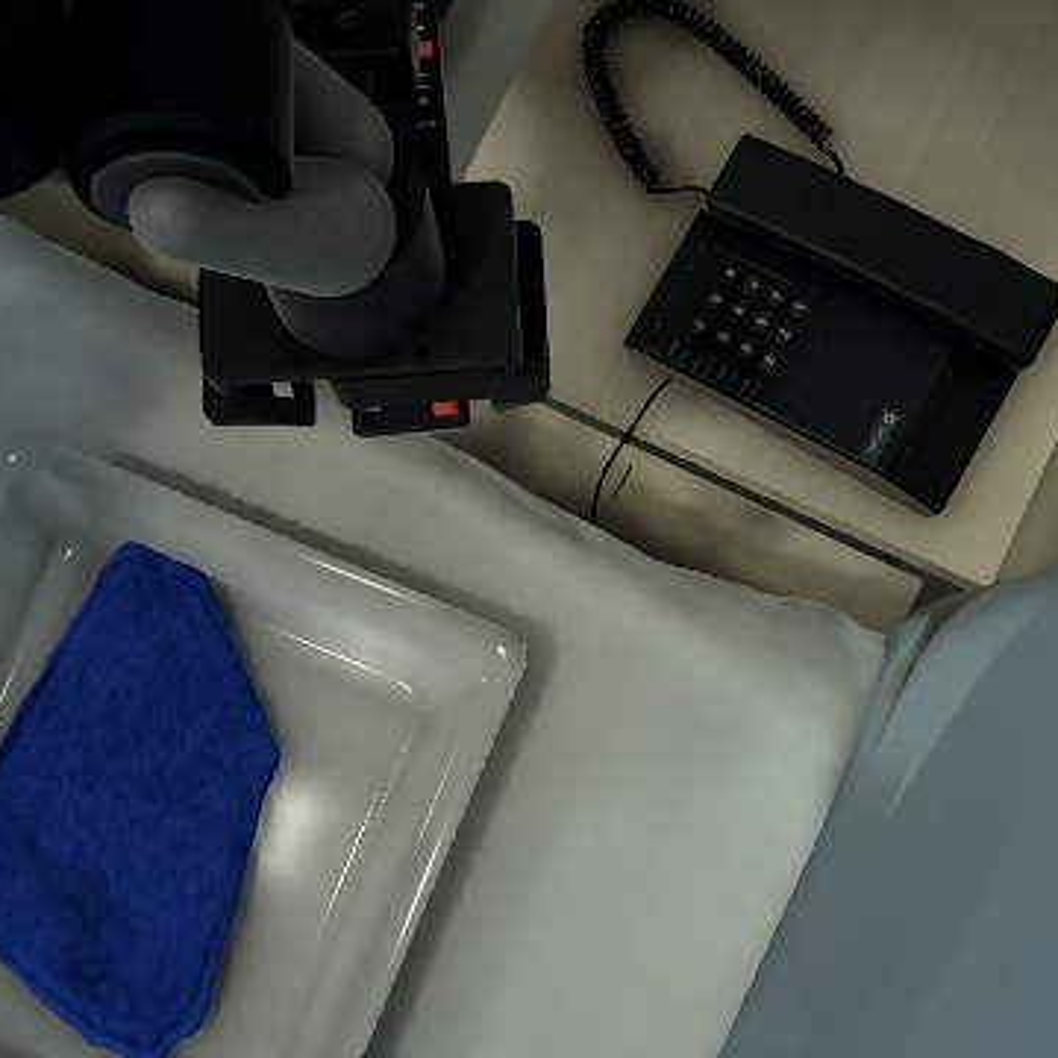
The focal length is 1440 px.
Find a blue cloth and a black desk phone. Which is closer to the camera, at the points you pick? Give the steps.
Blue cloth: pixel (57, 824), depth ≈ 60.4 cm
Black desk phone: pixel (747, 292), depth ≈ 79.1 cm
Comparison: 60.4 < 79.1
Closer: blue cloth
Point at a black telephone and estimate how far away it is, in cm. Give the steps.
Position in the image: (747, 189)
Edge pixels: (723, 165), (1048, 333)
Span in pixels = sqrt((1048 - 723)^2 + (333 - 165)^2) = 366 px
Real span ≈ 19.5 cm
Distance = focal length * real span / span in pixels = 1440 * 19.5 / 366 = 76.7 cm
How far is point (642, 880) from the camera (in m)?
0.610
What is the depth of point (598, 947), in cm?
60.8
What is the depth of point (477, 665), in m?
0.589
